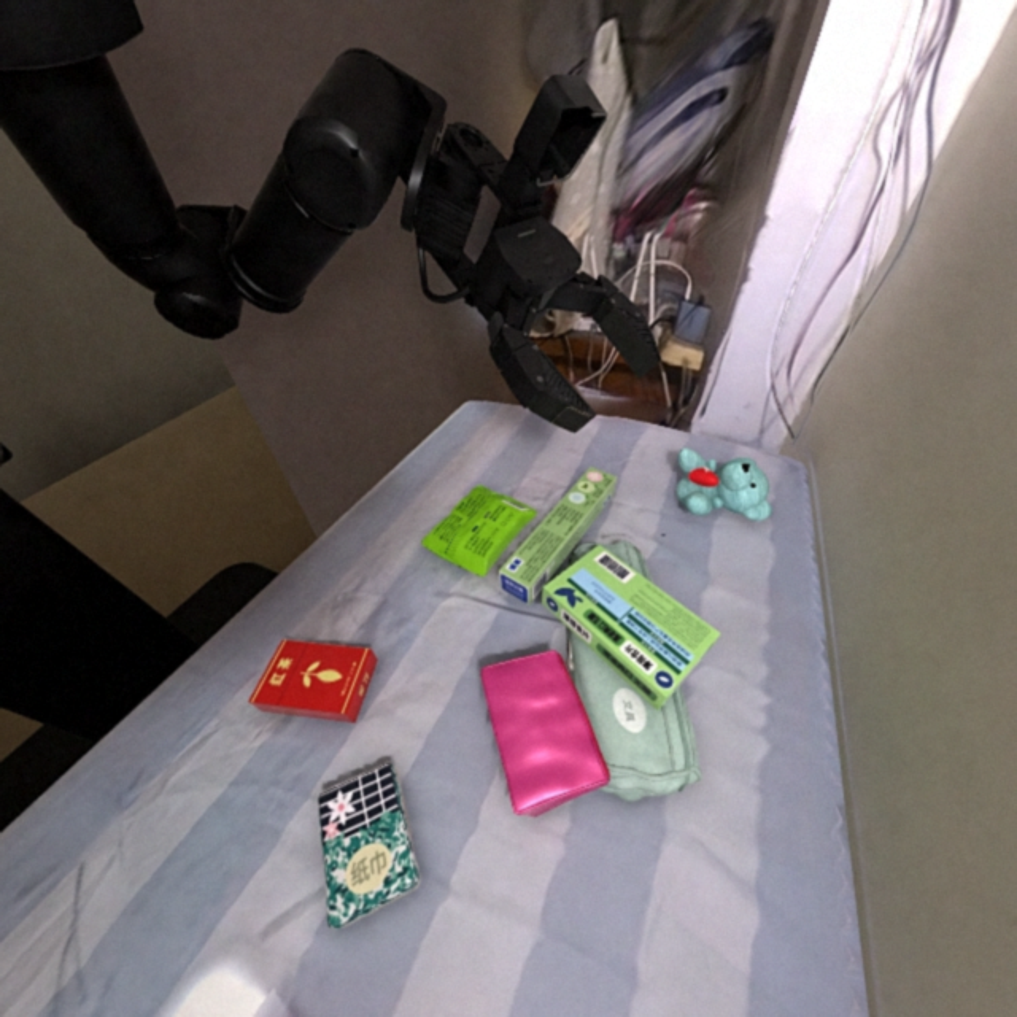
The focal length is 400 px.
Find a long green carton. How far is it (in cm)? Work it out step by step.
Pixel: (601, 487)
Edge pixels: (543, 521), (575, 545)
Span in the image = sqrt((575 - 543)^2 + (545 - 521)^2) = 40 px
Physical span: about 4.5 cm
Depth = focal length * physical span / span in the image = 400 * 4.5 / 40 = 45.0 cm
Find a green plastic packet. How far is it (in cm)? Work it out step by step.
Pixel: (485, 518)
Edge pixels: (454, 507), (504, 549)
Span in the image = sqrt((504 - 454)^2 + (549 - 507)^2) = 65 px
Physical span: about 7.6 cm
Depth = focal length * physical span / span in the image = 400 * 7.6 / 65 = 46.8 cm
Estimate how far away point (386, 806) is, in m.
0.272
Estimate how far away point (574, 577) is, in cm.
35.3
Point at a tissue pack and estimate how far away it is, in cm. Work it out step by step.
Pixel: (383, 841)
Edge pixels: (322, 854), (411, 835)
Span in the image = sqrt((411 - 322)^2 + (854 - 835)^2) = 91 px
Physical span: about 5.5 cm
Depth = focal length * physical span / span in the image = 400 * 5.5 / 91 = 24.2 cm
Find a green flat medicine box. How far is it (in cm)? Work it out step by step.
Pixel: (599, 585)
Edge pixels: (596, 654), (654, 586)
Span in the image = sqrt((654 - 596)^2 + (654 - 586)^2) = 89 px
Physical span: about 7.7 cm
Depth = focal length * physical span / span in the image = 400 * 7.7 / 89 = 34.6 cm
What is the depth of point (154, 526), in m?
1.504
